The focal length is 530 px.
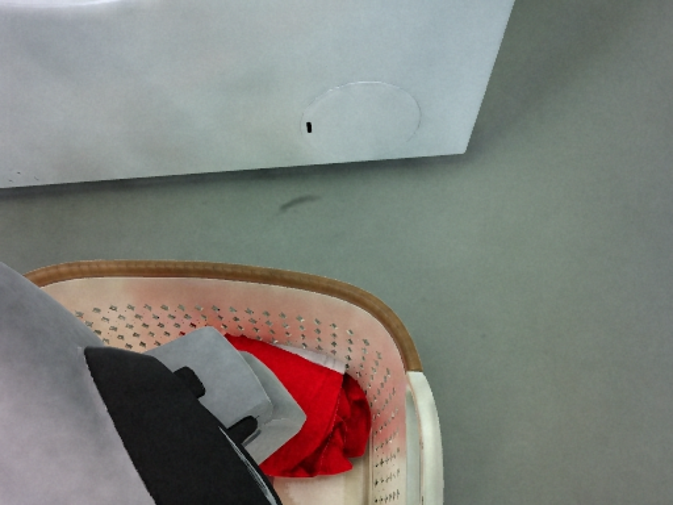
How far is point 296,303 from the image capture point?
35.9 cm

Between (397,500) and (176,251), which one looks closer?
(397,500)

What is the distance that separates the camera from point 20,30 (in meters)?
0.365

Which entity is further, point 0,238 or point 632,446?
point 0,238

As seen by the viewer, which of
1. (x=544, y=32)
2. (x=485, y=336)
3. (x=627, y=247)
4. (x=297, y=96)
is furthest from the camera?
(x=544, y=32)

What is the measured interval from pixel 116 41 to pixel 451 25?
0.799ft

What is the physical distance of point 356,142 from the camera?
1.652ft

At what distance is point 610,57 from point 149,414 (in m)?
0.675

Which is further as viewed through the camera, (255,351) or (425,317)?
(425,317)

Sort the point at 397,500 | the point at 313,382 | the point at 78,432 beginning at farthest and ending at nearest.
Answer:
the point at 313,382, the point at 397,500, the point at 78,432

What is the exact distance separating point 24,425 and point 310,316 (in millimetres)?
244

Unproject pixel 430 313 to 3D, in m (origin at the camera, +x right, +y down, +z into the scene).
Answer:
(0.087, 0.056, 0.487)

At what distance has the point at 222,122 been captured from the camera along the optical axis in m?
0.465

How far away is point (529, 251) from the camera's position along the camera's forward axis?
514 millimetres

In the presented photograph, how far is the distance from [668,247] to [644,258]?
2.8 centimetres

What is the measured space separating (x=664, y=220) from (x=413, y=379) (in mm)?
376

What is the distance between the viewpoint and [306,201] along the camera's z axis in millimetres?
547

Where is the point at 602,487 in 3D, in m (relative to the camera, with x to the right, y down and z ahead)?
(0.210, 0.185, 0.416)

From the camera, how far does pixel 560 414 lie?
1.451 feet

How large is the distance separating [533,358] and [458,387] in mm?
73

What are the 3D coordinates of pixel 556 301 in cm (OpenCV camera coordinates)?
(20.4, 4.6, 48.9)

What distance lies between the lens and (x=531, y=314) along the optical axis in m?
0.484

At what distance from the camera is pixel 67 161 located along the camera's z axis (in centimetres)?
49.7
